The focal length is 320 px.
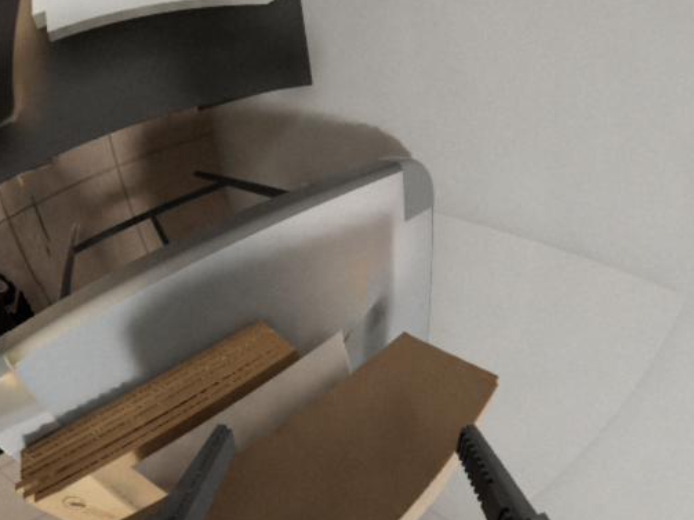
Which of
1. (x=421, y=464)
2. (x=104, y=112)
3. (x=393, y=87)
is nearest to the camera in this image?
(x=421, y=464)

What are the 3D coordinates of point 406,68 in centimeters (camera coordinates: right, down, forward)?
(9.2, -29.7, 42.5)

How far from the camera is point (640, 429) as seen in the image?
32.9 centimetres

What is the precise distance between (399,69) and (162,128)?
0.844m

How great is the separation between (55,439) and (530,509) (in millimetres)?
324

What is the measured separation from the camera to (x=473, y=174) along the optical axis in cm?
43.2

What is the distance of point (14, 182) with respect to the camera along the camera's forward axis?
1.849 feet

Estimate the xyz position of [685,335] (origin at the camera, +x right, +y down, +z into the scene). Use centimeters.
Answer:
(46.8, 10.4, 24.9)

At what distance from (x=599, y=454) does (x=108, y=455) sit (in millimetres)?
773

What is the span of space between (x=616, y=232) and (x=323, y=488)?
1.385ft

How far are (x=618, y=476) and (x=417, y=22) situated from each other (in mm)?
932

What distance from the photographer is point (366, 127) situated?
1.773 feet

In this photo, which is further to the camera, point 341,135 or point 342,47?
point 341,135

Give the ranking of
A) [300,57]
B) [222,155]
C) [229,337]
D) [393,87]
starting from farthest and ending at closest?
[222,155], [300,57], [393,87], [229,337]

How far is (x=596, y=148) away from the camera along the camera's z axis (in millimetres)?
282

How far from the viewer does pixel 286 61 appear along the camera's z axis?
0.503m

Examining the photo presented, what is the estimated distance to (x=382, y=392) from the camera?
0.190 meters

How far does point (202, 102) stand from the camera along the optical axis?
43.0 cm

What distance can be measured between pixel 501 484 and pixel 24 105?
1.918 feet

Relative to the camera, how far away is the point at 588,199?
317 millimetres

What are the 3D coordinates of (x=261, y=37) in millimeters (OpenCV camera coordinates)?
(-150, -393, 452)

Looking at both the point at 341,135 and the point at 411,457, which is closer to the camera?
the point at 411,457

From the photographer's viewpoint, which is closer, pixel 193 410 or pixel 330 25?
pixel 193 410
